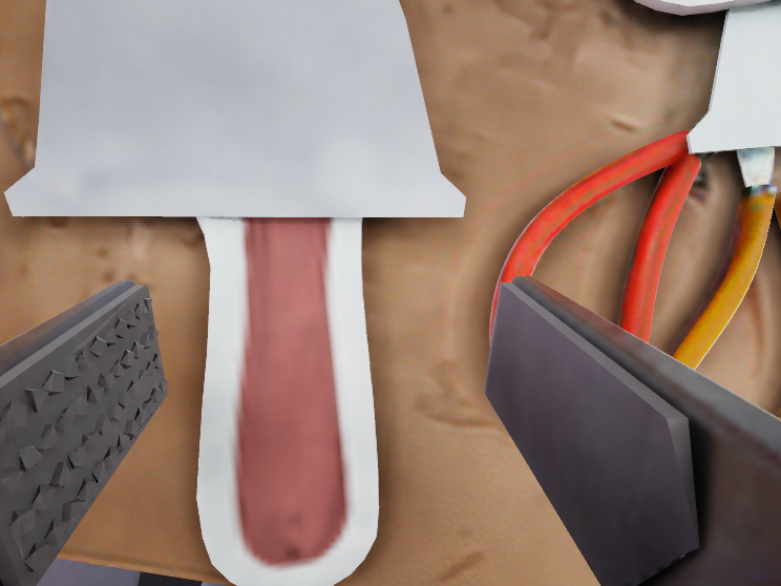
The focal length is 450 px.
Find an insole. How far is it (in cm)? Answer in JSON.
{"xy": [316, 389], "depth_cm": 13.8}
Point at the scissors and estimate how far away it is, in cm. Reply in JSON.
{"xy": [692, 346], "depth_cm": 14.6}
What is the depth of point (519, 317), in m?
0.078
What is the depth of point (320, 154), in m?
0.132
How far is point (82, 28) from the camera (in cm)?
11.4
